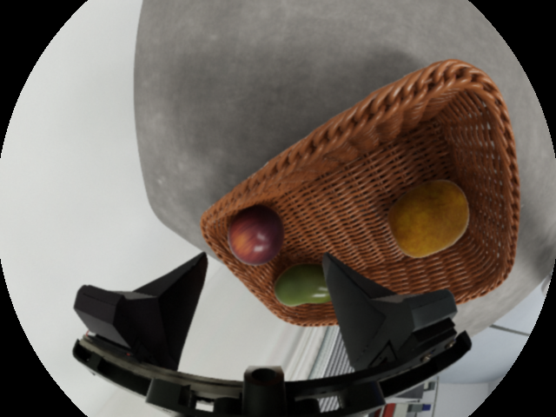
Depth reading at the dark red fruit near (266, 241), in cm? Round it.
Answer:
18 cm
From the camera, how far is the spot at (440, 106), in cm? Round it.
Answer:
8 cm
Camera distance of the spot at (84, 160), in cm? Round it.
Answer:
20 cm
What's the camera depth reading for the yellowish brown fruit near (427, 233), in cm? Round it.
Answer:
11 cm
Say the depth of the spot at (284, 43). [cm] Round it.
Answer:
13 cm
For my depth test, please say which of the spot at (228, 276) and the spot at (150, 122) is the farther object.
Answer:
the spot at (228, 276)
